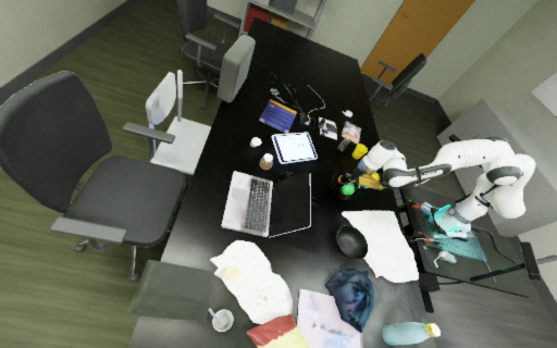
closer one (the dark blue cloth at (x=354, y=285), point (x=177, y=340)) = point (x=177, y=340)
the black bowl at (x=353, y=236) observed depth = 1231 millimetres
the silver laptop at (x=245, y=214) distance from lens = 1111 millimetres
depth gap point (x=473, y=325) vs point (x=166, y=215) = 789 millimetres
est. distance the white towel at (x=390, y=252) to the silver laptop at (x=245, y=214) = 783 millimetres
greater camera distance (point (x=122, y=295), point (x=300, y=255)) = point (x=122, y=295)
